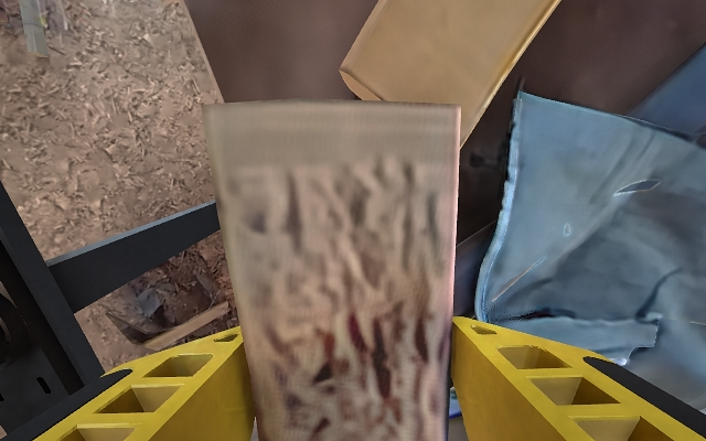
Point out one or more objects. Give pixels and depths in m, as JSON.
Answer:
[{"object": "rough block", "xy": [340, 342], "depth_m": 0.075}]

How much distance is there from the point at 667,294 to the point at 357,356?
193 mm

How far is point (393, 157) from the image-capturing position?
0.208 feet

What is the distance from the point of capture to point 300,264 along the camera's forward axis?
66mm

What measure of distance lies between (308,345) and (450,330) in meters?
0.04

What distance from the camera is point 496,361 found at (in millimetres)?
62

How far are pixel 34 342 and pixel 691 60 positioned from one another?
0.41 m

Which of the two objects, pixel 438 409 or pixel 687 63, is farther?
pixel 687 63

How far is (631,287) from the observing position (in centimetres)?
16.1

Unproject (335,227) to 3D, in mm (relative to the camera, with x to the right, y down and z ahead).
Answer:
(-4, 2, 65)

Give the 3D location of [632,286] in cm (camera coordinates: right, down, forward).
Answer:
(16.2, 3.8, 16.1)

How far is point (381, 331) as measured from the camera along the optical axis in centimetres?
7.6

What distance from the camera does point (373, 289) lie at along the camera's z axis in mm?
72

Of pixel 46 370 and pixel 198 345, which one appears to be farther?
pixel 46 370

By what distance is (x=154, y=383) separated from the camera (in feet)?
0.19

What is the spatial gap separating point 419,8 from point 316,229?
0.262 feet

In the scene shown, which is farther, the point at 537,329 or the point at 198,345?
the point at 537,329

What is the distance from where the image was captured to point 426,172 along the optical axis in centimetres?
6.6
